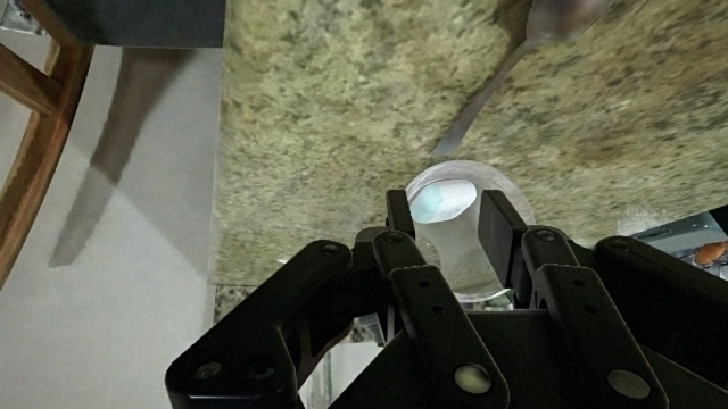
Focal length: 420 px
| range to the spot at pixel x=6, y=84 (cm) | 59 |
| depth margin the spot at pixel x=568, y=144 over the metal spoon at x=545, y=23 (cm) | 13 |
| more remote of the spot at pixel x=71, y=101 and the small rounded container at x=448, y=202 | spot at pixel x=71, y=101 |
